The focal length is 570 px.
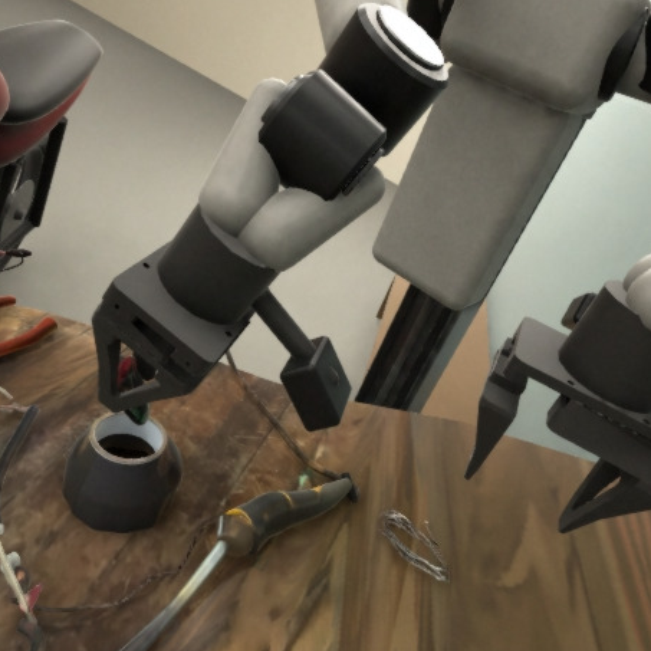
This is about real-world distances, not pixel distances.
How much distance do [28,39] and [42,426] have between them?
5.079 ft

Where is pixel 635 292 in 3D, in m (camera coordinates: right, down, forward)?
(0.148, -0.015, 0.275)

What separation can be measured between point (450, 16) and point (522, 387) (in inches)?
21.36

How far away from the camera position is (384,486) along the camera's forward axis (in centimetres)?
51.1

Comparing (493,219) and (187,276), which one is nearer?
(187,276)

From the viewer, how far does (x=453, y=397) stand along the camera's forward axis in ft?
5.045

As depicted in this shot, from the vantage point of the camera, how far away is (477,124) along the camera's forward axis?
0.718 m

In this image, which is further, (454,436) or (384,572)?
(454,436)

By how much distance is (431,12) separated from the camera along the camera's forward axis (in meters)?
0.741

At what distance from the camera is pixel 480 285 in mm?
788

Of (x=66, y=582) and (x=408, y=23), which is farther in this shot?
(x=66, y=582)

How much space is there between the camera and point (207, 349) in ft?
0.959

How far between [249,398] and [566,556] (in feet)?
1.070

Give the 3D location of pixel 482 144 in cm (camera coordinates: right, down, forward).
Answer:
(19.4, -22.3, 71.9)

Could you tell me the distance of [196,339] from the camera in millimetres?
292

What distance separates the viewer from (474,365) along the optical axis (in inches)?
68.27

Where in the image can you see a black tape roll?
(138, 482)

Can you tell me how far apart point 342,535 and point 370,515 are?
0.123 feet
